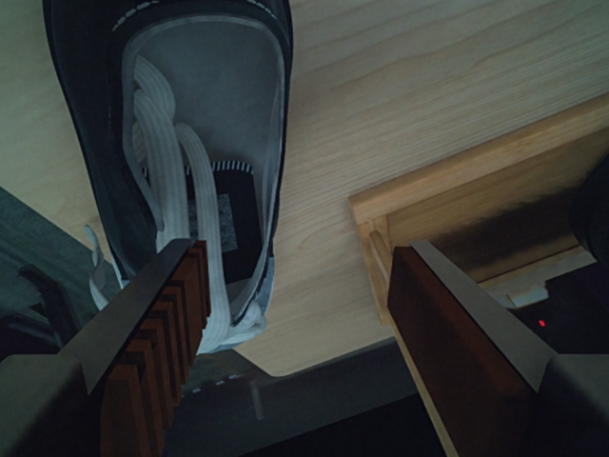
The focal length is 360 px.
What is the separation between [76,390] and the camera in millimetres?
31

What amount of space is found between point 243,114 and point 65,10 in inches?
2.52

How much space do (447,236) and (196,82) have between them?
9.27 inches

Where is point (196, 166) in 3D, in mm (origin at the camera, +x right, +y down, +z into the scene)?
(-39, -22, 126)

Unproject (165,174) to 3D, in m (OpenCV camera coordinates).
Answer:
(-0.044, -0.017, 0.111)

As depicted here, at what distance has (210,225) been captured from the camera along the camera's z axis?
12.3 centimetres

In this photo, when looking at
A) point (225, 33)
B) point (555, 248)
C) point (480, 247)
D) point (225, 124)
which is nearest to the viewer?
point (225, 33)

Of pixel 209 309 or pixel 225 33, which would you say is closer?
pixel 209 309

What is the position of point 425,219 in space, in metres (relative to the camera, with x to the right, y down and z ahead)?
(0.088, -0.007, 0.261)

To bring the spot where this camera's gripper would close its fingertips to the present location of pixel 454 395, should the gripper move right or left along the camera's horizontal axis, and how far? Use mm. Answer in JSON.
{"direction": "right", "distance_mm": 20}

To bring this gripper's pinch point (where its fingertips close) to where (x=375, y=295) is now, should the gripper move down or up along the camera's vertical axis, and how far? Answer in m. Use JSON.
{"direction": "down", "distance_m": 0.053}

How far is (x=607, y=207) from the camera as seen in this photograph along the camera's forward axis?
266mm

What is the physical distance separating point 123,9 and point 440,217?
24.6cm

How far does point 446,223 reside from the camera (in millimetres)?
273

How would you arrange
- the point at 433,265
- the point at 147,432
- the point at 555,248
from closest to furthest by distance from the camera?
the point at 147,432 → the point at 433,265 → the point at 555,248

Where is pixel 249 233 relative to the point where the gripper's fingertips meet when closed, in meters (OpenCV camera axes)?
(-0.023, -0.007, 0.082)

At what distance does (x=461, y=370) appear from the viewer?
0.144 ft

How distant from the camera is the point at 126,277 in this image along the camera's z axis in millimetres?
177

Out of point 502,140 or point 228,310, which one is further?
point 502,140

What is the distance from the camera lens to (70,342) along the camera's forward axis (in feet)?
0.129

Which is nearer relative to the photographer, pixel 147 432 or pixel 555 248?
pixel 147 432

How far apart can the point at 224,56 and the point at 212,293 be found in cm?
7.7

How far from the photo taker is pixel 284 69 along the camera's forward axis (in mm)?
77

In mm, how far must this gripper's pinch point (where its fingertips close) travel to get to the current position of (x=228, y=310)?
59

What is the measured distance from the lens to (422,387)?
310 mm

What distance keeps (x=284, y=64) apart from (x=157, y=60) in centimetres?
5.5

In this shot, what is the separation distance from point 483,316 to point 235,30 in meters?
0.105
